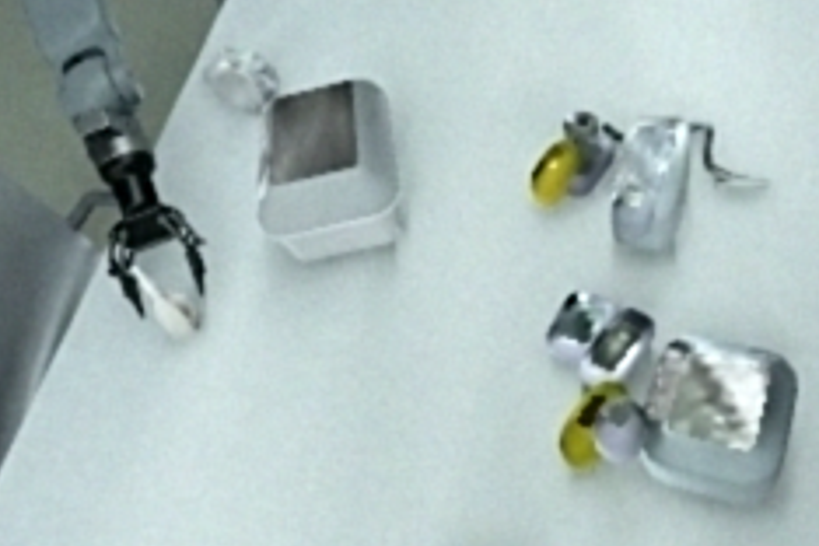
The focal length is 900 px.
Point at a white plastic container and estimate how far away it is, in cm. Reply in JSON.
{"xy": [341, 141], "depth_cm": 106.8}
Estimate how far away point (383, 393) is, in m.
1.014
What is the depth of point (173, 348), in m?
1.123
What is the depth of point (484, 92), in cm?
125.6
